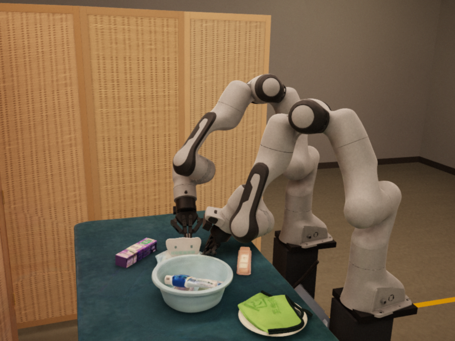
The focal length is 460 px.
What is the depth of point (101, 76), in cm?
228.4
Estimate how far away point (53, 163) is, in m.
2.31
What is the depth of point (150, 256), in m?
1.79
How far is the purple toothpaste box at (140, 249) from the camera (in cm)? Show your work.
Real size ≈ 19.0 cm
Opposite edges: (115, 264), (156, 241)
Apparent size = √((156 − 115)² + (264 − 241)²) = 47 px
Depth = focal length × real size ÷ apparent size = 460 × 19.0 ÷ 47 = 186.0 cm
